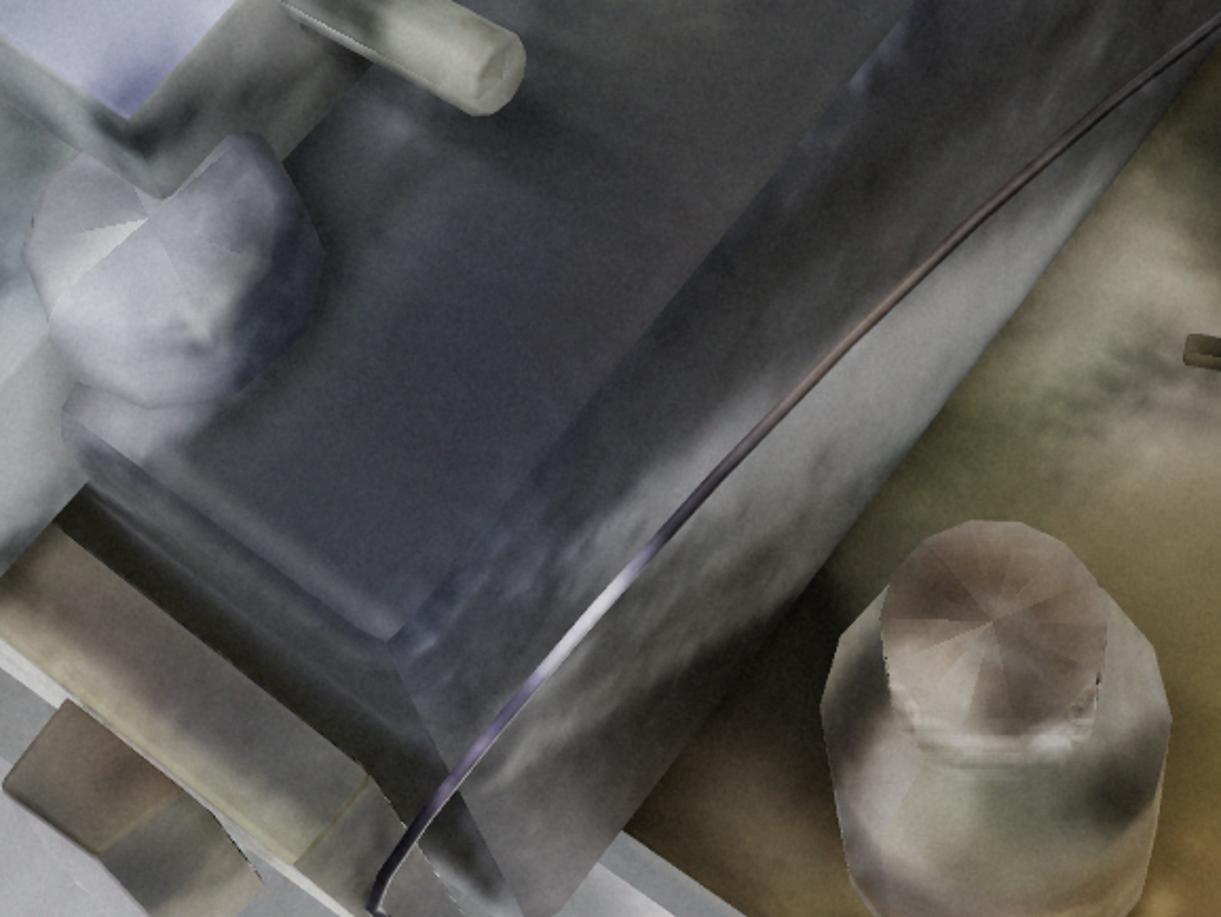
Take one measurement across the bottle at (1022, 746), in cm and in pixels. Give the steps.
Physical span: about 2.8 cm
Edges: (832, 778), (1172, 721)
Apparent span = sqrt((1172 - 832)^2 + (778 - 721)^2) = 345 px
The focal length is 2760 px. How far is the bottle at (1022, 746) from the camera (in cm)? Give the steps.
Distance from the camera = focal length * physical span / apparent span = 2760 * 2.8 / 345 = 22.4 cm
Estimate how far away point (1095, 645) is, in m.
0.208
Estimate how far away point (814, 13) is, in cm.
21.1
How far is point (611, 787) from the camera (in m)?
0.243
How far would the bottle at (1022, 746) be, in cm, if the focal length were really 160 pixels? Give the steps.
Distance from the camera = focal length * physical span / apparent span = 160 * 2.8 / 345 = 1.3 cm
